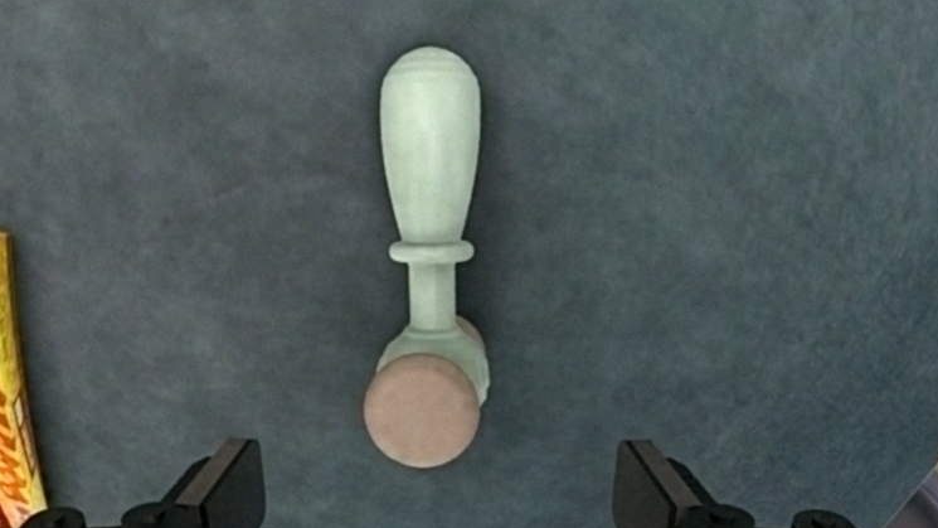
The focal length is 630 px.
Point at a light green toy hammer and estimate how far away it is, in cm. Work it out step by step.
Location: (432, 355)
Edges: (422, 467), (445, 49)
Size in pixels = sqrt((445 - 422)**2 + (467 - 49)**2) = 419 px
Real size ~ 12.4 cm
Depth = focal length * real size / size in pixels = 630 * 12.4 / 419 = 18.6 cm
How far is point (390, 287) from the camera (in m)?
0.236
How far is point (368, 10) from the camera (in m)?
0.196
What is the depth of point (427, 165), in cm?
18.5
